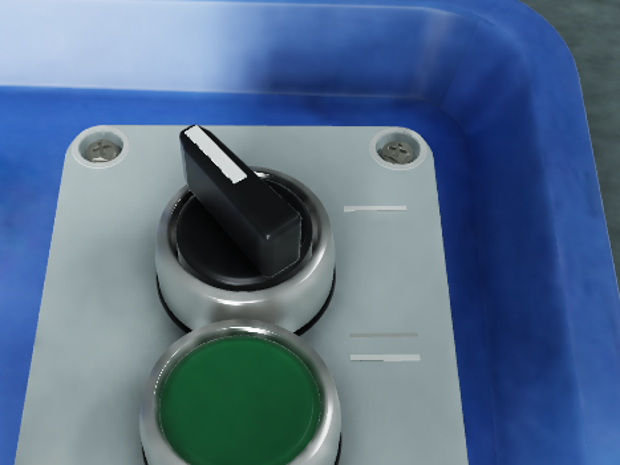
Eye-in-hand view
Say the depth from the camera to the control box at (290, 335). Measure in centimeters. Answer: around 13.3 cm
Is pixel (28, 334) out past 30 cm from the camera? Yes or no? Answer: no
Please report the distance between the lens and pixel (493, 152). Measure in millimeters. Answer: around 252 mm
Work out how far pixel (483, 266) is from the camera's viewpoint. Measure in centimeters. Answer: around 23.8 cm
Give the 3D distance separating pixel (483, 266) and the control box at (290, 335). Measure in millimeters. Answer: around 116 mm
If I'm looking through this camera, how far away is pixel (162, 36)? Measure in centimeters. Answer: around 26.8 cm
